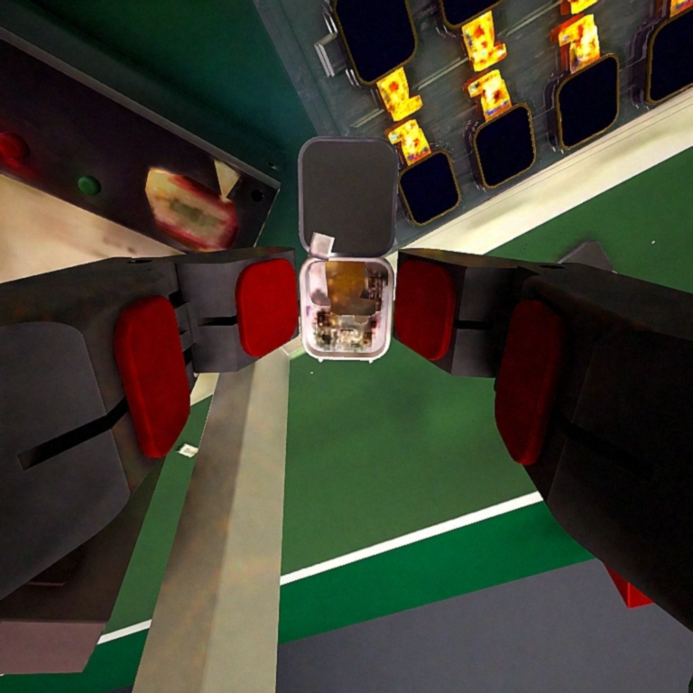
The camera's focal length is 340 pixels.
What is the depth value of the watch screen at (594, 81), in inches? Tell me briefly.
I'd say 7.7 inches.
Quick one: depth of the point at (438, 332), in inches? Tell me briefly.
I'd say 4.2 inches.
I'd like to know the distance between the watch screen at (594, 81) and the white rail at (642, 155). Answer in inches. Tell me briefly.
~3.0 inches
